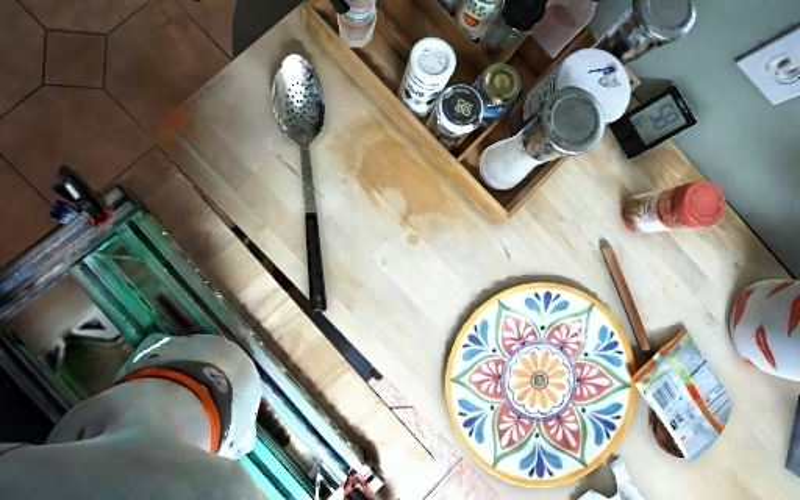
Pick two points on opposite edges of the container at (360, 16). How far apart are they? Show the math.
Real size ≈ 4.3 cm
Edges: (337, 23), (374, 23)
Size in the image = 374 − 337 = 37 px
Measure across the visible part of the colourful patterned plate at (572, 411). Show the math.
Real size ≈ 26.5 cm
Edges: (540, 283), (540, 487)
Size in the image = 487 − 283 = 204 px
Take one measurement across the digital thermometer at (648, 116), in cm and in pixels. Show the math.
Real size ≈ 6.1 cm
Edges: (640, 103), (663, 141)
Size in the image = √((663 − 640)² + (141 − 103)²) = 44 px
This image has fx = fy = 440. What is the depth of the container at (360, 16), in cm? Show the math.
Distance = focal length × real size ÷ size in the image = 440 × 4.3 ÷ 37 = 51.1 cm
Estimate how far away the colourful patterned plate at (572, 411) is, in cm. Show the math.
Distance = focal length × real size ÷ size in the image = 440 × 26.5 ÷ 204 = 57.2 cm
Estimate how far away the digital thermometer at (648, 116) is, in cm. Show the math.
Distance = focal length × real size ÷ size in the image = 440 × 6.1 ÷ 44 = 61.0 cm
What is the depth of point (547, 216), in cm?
60.8
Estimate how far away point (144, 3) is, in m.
1.435
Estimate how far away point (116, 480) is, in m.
0.201
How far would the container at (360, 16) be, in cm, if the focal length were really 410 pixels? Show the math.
Distance = focal length × real size ÷ size in the image = 410 × 4.3 ÷ 37 = 47.6 cm
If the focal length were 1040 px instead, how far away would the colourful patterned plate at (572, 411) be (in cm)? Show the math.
Distance = focal length × real size ÷ size in the image = 1040 × 26.5 ÷ 204 = 135.1 cm
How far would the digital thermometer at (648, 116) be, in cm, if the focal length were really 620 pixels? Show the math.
Distance = focal length × real size ÷ size in the image = 620 × 6.1 ÷ 44 = 86.0 cm
